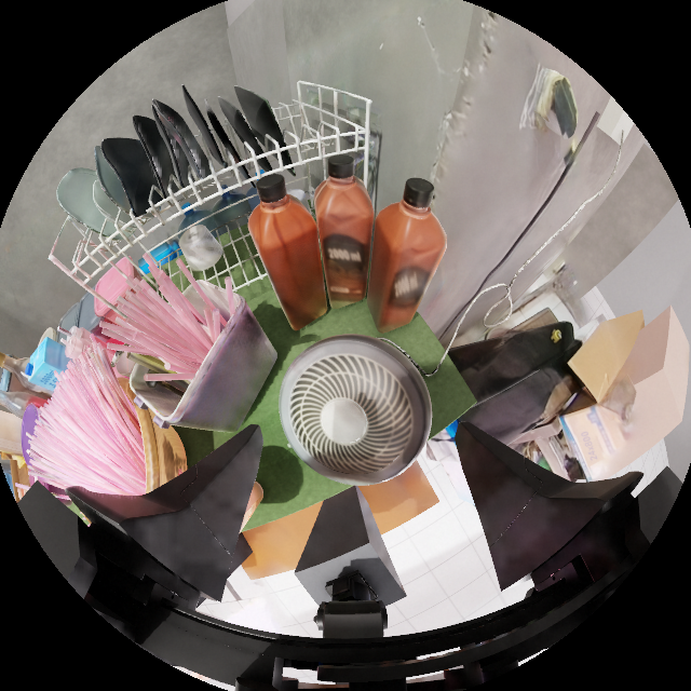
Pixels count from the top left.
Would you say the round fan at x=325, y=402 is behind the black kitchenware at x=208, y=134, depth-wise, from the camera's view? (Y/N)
Y
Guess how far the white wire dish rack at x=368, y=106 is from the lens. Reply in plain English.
It's about 204 millimeters away.
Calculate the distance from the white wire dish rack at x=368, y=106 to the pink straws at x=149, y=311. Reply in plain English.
approx 356 millimeters
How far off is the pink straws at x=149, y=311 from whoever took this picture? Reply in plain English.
Roughly 227 millimeters from the viewpoint.
